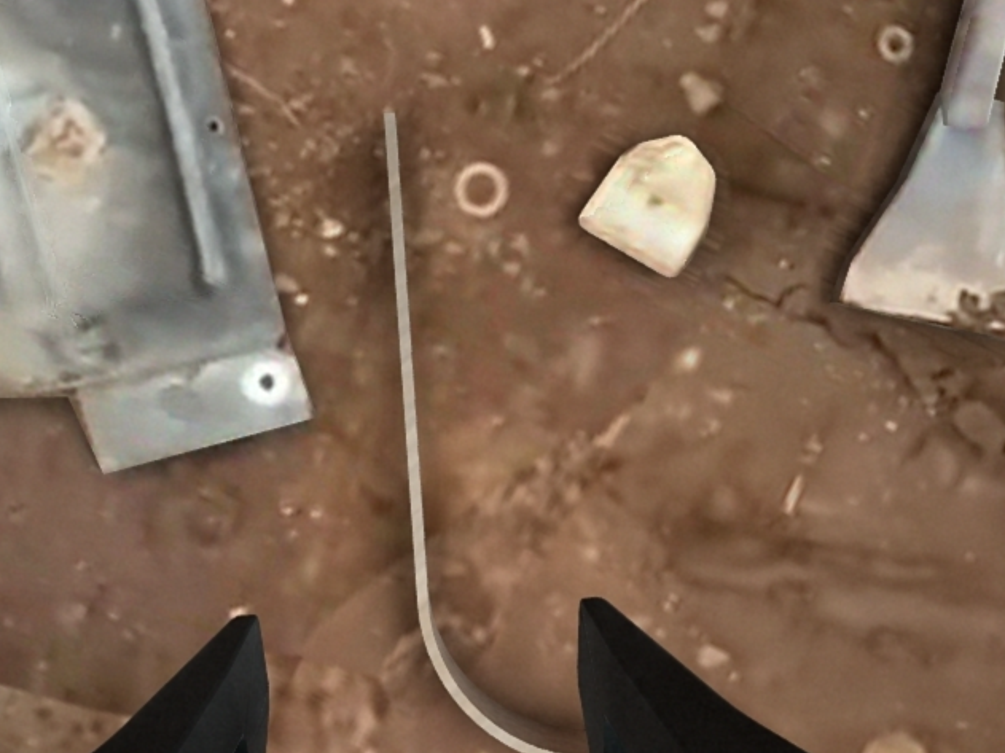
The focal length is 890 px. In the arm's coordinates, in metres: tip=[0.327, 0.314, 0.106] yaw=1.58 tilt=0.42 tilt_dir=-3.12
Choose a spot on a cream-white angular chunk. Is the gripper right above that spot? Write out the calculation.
Cream-white angular chunk: at (633, 199)
Going straight down, the gripper lands at: (419, 483)
Offset right in the image ≈ 0.067 m
Offset up in the image ≈ 0.078 m
Image right, in the arm's axes = (cos(yaw), sin(yaw)) = (cos(1.58), sin(1.58)) = (-0.009, 1.000)
Image up, in the arm's axes = (-sin(yaw), cos(yaw)) = (-1.000, -0.009)
Move = offset right * image right + offset up * image up = 0.067 * (-0.009, 1.000) + 0.078 * (-1.000, -0.009) = (-0.079, 0.066) m
New position = tip + move = (0.327, 0.314) + (-0.079, 0.066) = (0.248, 0.380) m
Length of the move = sqrt((-0.079)^2 + 0.066^2) = 0.103 m
Lined up (within 0.02 m)? 0.103 >= 0.02, so no
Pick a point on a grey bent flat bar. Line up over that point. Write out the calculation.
Grey bent flat bar: at (491, 712)
Going straight down, the gripper lands at: (419, 483)
Offset right in the image ≈ 0.017 m
Offset up in the image ≈ -0.069 m
Image right, in the arm's axes = (cos(yaw), sin(yaw)) = (cos(1.58), sin(1.58)) = (-0.009, 1.000)
Image up, in the arm's axes = (-sin(yaw), cos(yaw)) = (-1.000, -0.009)
Move = offset right * image right + offset up * image up = 0.017 * (-0.009, 1.000) + (-0.069) * (-1.000, -0.009) = (0.069, 0.018) m
New position = tip + move = (0.327, 0.314) + (0.069, 0.018) = (0.396, 0.332) m
Length of the move = sqrt(0.069^2 + 0.018^2) = 0.071 m
Lined up already (within 0.02 m)? 0.071 >= 0.02, so no
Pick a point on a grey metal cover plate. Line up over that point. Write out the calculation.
Grey metal cover plate: at (166, 328)
Going straight down, the gripper lands at: (419, 483)
Offset right in the image ≈ -0.074 m
Offset up in the image ≈ 0.049 m
Image right, in the arm's axes = (cos(yaw), sin(yaw)) = (cos(1.58), sin(1.58)) = (-0.009, 1.000)
Image up, in the arm's axes = (-sin(yaw), cos(yaw)) = (-1.000, -0.009)
Move = offset right * image right + offset up * image up = -0.074 * (-0.009, 1.000) + 0.049 * (-1.000, -0.009) = (-0.048, -0.074) m
New position = tip + move = (0.327, 0.314) + (-0.048, -0.074) = (0.279, 0.240) m
Length of the move = sqrt((-0.048)^2 + (-0.074)^2) = 0.088 m
Lined up already (within 0.02 m)? 0.088 >= 0.02, so no
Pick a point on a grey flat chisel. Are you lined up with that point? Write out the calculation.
Grey flat chisel: at (946, 214)
Going straight down, the gripper lands at: (419, 483)
Offset right in the image ≈ 0.161 m
Offset up in the image ≈ 0.070 m
Image right, in the arm's axes = (cos(yaw), sin(yaw)) = (cos(1.58), sin(1.58)) = (-0.009, 1.000)
Image up, in the arm's axes = (-sin(yaw), cos(yaw)) = (-1.000, -0.009)
Move = offset right * image right + offset up * image up = 0.161 * (-0.009, 1.000) + 0.070 * (-1.000, -0.009) = (-0.071, 0.160) m
New position = tip + move = (0.327, 0.314) + (-0.071, 0.160) = (0.256, 0.474) m
Length of the move = sqrt((-0.071)^2 + 0.160^2) = 0.175 m
Lined up (within 0.02 m)? 0.175 >= 0.02, so no
